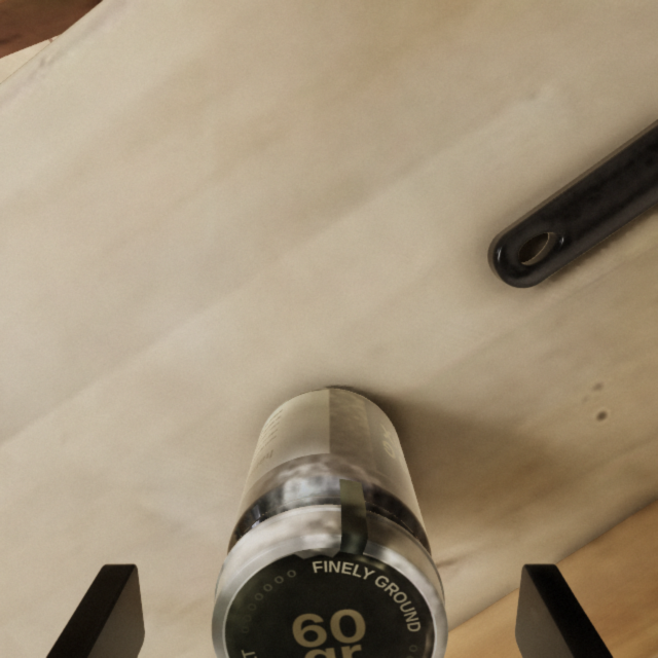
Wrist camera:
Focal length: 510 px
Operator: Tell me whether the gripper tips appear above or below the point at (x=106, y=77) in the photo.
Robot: Below
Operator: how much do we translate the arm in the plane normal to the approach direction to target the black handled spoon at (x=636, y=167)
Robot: 9.5 centimetres right, 9.7 centimetres up
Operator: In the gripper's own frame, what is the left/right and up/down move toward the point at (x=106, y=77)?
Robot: 7.2 centimetres left, 12.5 centimetres up
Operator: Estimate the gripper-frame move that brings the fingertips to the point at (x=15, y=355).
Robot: 11.5 centimetres left, 3.1 centimetres up, 7.0 centimetres forward
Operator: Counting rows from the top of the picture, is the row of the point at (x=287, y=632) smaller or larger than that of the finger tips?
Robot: Larger
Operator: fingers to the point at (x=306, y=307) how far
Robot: Approximately 8.5 centimetres
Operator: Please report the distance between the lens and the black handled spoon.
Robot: Approximately 15.7 centimetres
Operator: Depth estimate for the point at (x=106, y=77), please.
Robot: Approximately 16.4 centimetres
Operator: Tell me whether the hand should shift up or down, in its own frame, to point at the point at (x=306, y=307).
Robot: Up
